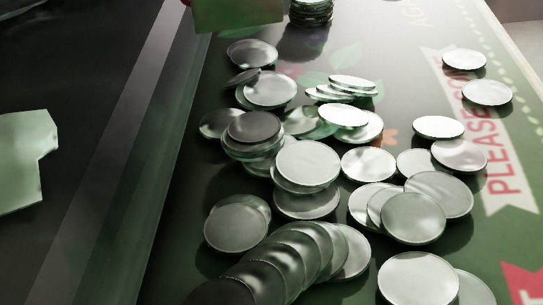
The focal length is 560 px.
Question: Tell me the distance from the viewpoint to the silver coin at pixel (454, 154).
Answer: ~8.6 in

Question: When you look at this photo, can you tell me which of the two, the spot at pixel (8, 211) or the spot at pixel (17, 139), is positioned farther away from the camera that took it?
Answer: the spot at pixel (17, 139)

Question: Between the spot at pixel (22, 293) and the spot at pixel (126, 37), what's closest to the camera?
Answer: the spot at pixel (22, 293)

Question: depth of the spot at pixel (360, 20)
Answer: ~12.5 in

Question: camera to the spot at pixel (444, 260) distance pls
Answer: ~7.0 in

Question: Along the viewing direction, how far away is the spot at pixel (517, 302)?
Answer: ~6.7 in

